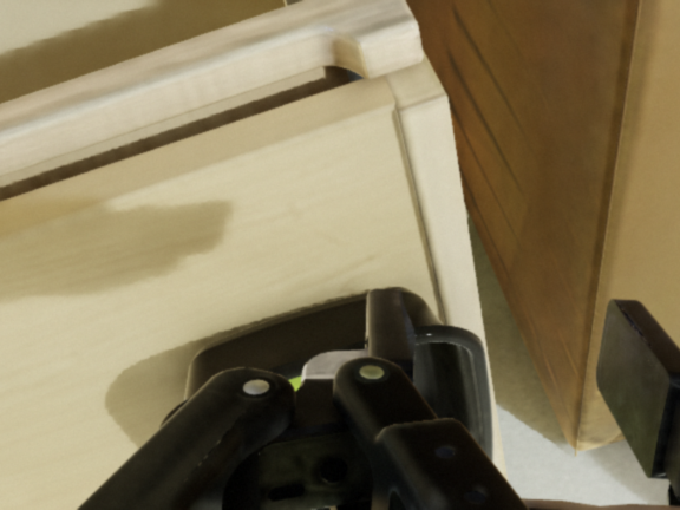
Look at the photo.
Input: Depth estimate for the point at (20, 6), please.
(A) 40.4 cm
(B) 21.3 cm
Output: A
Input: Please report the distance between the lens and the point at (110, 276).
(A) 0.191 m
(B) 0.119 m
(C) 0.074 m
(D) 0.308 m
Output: D
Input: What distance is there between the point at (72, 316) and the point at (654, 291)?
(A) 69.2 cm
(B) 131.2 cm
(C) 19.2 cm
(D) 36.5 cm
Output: D
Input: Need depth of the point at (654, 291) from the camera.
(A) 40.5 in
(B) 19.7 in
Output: B
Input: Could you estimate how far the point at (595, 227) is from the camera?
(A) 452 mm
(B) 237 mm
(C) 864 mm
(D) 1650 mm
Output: A
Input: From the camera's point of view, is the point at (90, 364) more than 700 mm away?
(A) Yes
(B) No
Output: B
